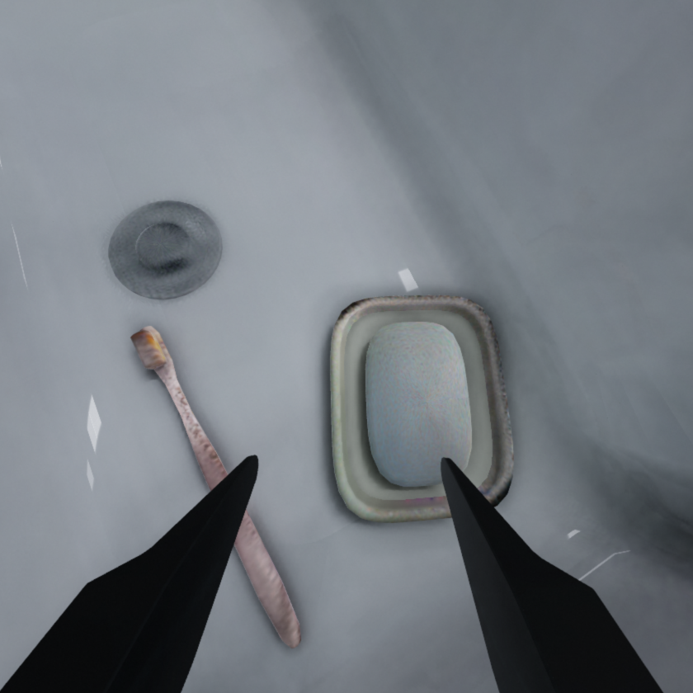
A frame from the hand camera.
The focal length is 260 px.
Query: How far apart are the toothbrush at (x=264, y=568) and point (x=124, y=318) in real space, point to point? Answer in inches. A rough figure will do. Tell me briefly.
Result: The 3D distance between the toothbrush at (x=264, y=568) and point (x=124, y=318) comes to 6 inches.
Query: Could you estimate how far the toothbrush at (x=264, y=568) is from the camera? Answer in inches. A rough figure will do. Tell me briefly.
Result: Along the camera's viewing axis, the toothbrush at (x=264, y=568) is 6 inches out.
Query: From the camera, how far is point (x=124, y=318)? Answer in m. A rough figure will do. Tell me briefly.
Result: Measured from the camera, point (x=124, y=318) is 0.17 metres away.
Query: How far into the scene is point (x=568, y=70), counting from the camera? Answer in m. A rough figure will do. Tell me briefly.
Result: The range from the camera to point (x=568, y=70) is 0.10 metres.
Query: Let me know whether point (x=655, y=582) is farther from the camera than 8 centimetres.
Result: yes
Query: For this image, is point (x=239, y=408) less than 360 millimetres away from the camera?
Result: yes
